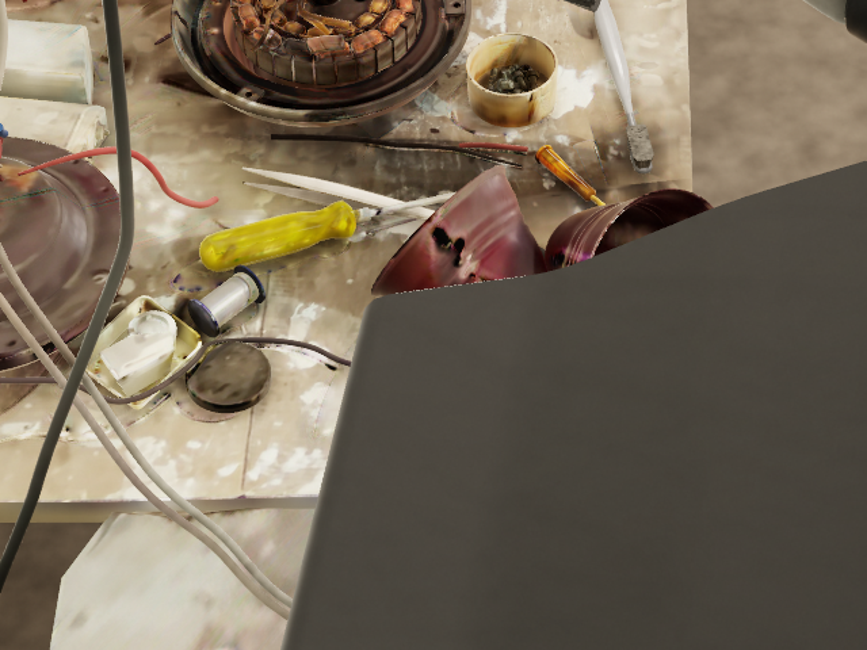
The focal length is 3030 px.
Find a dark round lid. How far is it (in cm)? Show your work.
Location: (247, 378)
Edge pixels: (185, 377), (272, 377)
Apparent size = 272 - 185 = 87 px
Physical size ≈ 5.3 cm
Distance = focal length * physical size / apparent size = 3030 * 5.3 / 87 = 184.6 cm
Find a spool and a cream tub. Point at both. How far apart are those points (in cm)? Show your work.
Spool: at (243, 287), depth ≈ 187.8 cm
Cream tub: at (480, 65), depth ≈ 201.2 cm
Offset across the image ≈ 21.1 cm
Depth offset = 201.2 - 187.8 = 13.4 cm
Straight-line distance = sqrt(offset across the image^2 + depth offset^2) = sqrt(21.1^2 + 13.4^2) = 25.0 cm
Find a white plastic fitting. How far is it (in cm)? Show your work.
Location: (149, 343)
Edge pixels: (128, 326), (162, 376)
Apparent size = sqrt((162 - 128)^2 + (376 - 326)^2) = 60 px
Physical size ≈ 3.8 cm
Distance = focal length * physical size / apparent size = 3030 * 3.8 / 60 = 191.9 cm
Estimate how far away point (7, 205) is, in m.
1.869
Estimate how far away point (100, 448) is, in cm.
182.8
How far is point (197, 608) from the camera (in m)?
1.537
